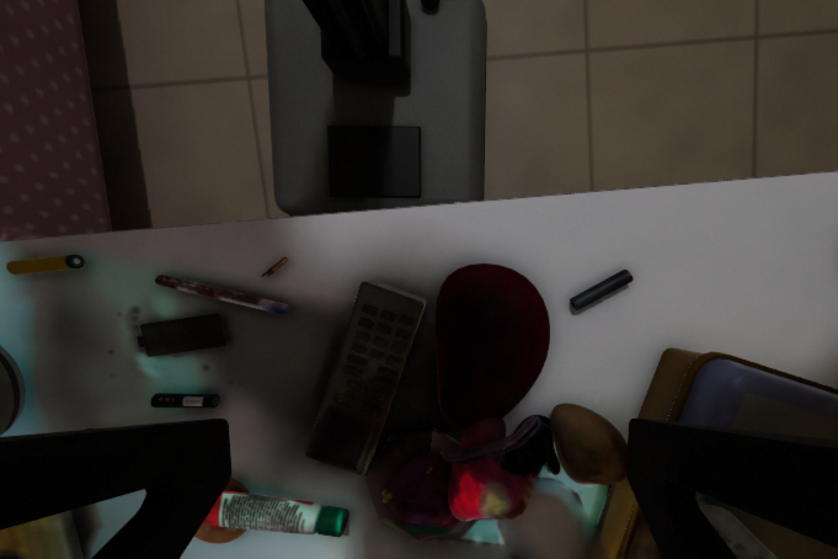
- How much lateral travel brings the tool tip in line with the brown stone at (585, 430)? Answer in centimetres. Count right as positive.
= 8.7
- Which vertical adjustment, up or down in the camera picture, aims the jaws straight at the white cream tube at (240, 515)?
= down
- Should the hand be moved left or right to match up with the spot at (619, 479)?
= right
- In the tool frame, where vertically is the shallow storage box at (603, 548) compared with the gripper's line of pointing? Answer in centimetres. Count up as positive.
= -16.8
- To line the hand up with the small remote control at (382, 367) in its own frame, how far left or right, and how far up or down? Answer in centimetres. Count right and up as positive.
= [-4.9, -3.2]
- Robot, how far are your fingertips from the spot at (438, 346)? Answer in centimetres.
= 16.4
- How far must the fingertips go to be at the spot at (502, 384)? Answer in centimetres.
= 16.3
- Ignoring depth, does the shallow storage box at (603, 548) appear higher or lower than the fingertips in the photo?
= Lower
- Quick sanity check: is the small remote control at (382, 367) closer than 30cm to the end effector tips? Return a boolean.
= True
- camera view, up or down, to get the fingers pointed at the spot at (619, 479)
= down
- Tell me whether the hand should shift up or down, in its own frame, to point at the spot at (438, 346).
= down
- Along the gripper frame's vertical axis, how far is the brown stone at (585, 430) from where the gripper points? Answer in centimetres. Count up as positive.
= -7.1
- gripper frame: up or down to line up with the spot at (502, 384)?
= down
